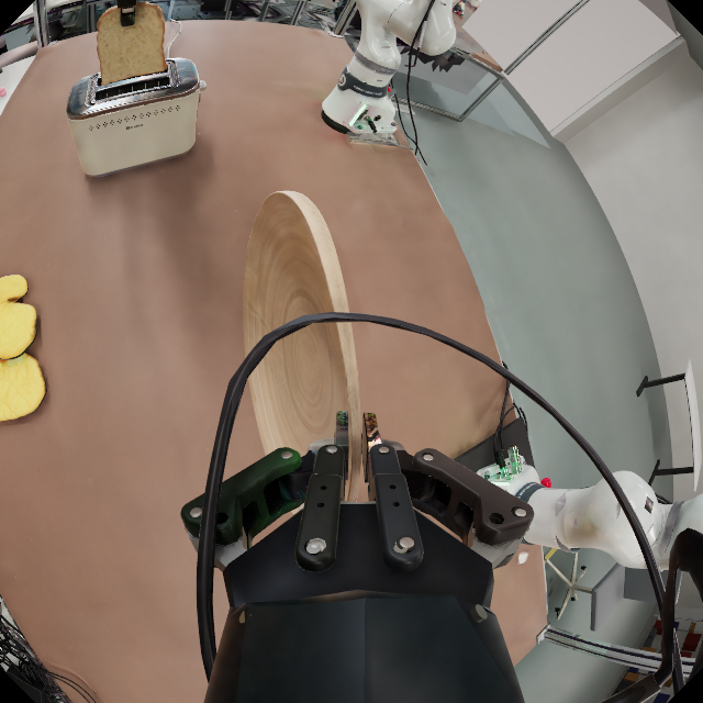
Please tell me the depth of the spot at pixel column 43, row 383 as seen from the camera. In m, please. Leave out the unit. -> 0.35
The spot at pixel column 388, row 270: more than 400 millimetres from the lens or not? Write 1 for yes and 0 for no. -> 1
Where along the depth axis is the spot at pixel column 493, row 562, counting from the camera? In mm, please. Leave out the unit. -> 86
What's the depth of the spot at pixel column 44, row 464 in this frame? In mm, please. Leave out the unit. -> 329
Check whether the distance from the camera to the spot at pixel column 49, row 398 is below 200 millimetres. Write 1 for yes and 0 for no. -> 0
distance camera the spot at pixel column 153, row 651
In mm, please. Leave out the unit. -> 309
